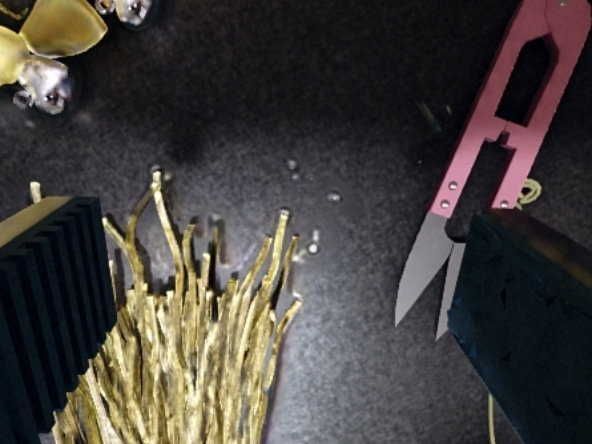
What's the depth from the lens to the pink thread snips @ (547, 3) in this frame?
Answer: 138 millimetres.
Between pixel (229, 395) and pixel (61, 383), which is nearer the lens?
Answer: Pixel (61, 383).
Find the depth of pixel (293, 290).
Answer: 144 millimetres.
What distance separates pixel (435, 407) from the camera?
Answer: 151 millimetres.
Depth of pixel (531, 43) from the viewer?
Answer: 144 millimetres.
